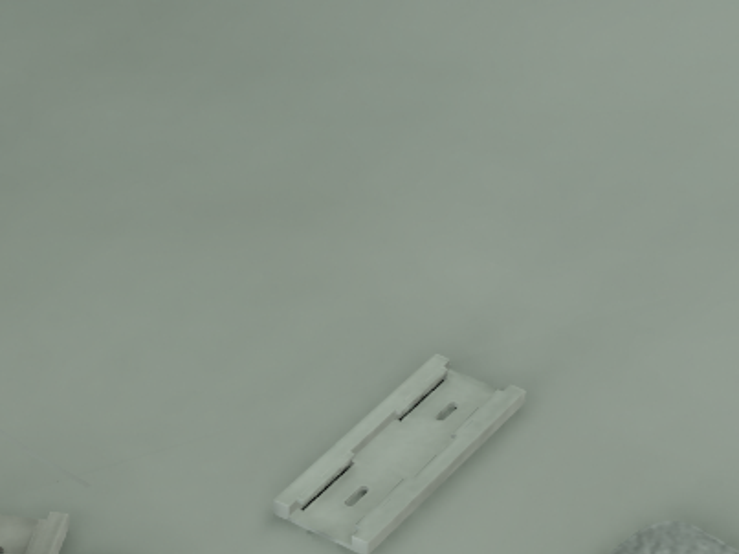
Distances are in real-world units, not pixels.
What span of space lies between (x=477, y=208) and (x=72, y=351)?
19.3cm

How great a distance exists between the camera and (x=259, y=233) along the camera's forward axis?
1011 mm

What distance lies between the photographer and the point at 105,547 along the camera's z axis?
0.848m

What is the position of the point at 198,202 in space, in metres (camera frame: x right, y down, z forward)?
(-0.072, -0.031, 1.029)

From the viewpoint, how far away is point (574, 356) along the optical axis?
3.100ft

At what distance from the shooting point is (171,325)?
95.6 centimetres

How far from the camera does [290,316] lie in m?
0.963

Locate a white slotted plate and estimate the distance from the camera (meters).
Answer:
[393,485], 0.874 meters

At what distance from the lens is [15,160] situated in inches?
41.47

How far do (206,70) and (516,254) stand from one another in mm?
199

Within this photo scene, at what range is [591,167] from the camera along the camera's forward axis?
1.058m

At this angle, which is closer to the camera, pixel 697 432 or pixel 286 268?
pixel 697 432

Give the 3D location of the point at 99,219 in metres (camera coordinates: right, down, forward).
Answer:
(-0.113, -0.024, 1.017)

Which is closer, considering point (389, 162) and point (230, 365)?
point (230, 365)

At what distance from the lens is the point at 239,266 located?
991mm

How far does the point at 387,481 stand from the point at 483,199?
0.197 m

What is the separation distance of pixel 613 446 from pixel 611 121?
233 millimetres

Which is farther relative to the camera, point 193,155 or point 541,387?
point 193,155
